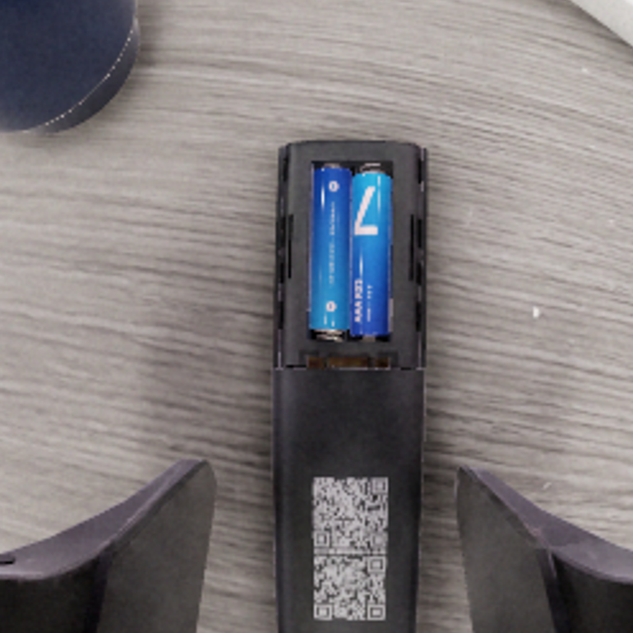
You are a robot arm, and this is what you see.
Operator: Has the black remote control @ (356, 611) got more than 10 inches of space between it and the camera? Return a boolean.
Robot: false
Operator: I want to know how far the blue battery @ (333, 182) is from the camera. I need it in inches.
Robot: 6.1 inches
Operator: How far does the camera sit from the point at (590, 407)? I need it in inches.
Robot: 6.3 inches
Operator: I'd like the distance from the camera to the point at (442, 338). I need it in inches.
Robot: 6.5 inches
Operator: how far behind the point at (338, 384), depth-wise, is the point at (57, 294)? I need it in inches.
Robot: 0.9 inches
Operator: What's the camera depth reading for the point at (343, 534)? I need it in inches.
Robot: 5.8 inches
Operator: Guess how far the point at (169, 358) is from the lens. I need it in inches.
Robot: 6.7 inches
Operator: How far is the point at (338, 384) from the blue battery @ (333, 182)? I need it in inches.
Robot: 2.0 inches
